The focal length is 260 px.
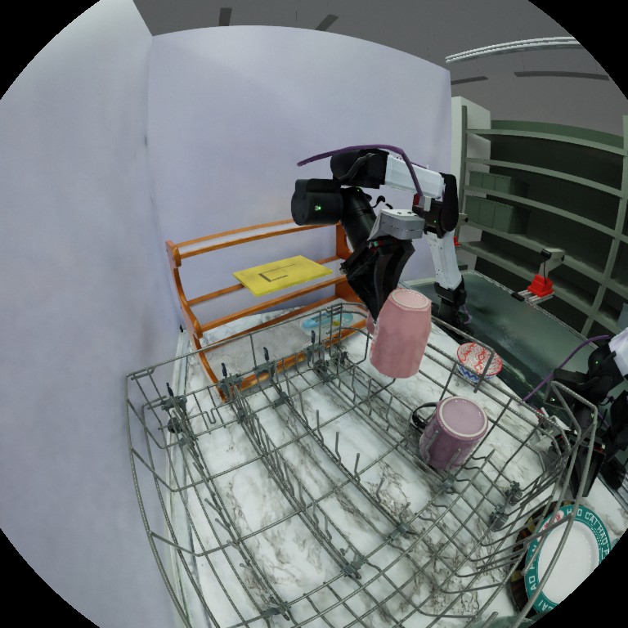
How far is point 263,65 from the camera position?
0.492 meters

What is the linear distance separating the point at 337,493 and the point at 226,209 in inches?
28.53

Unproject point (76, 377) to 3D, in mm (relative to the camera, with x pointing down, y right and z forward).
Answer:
(73, -273, 207)

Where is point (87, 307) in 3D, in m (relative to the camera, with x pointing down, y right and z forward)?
(-0.009, -0.304, 0.259)

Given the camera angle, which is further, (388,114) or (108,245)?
(388,114)

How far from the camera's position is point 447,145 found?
0.790m

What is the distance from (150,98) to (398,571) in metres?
1.103

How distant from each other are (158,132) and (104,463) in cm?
74.6

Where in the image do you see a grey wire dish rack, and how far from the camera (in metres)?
[321, 366], 0.551 metres

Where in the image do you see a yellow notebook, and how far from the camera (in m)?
(279, 277), 0.631 m

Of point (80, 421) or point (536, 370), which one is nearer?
point (80, 421)

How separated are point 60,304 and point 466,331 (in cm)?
87.3

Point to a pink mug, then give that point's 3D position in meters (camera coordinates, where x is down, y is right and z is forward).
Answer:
(410,338), at (0.032, 0.127, 0.326)

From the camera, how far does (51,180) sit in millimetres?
162

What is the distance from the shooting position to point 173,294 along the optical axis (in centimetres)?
73.3

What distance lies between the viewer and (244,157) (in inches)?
24.46

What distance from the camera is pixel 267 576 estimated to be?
0.715ft

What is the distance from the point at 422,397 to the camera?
500 millimetres

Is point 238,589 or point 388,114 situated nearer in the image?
point 238,589

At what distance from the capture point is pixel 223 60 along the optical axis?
1.470 feet
